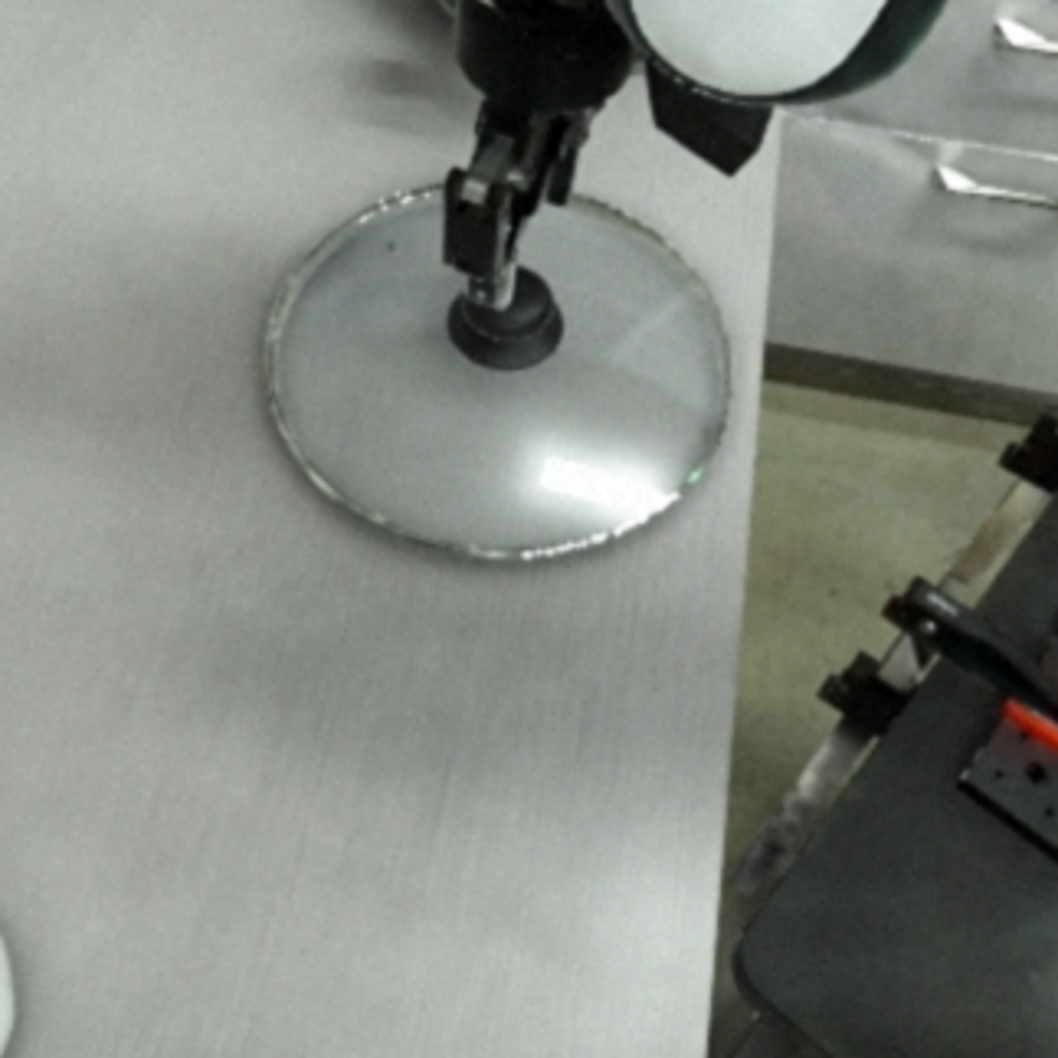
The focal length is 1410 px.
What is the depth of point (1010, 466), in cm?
86.2
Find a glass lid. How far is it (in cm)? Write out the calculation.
Pixel: (551, 397)
Endpoints: (265, 362), (733, 384)
Apparent size = sqrt((733 - 265)**2 + (384 - 362)**2) = 469 px
Real size ~ 24.3 cm
Depth = focal length * real size / apparent size = 1410 * 24.3 / 469 = 73.1 cm
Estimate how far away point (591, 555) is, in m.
0.68
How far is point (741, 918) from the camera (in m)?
1.47
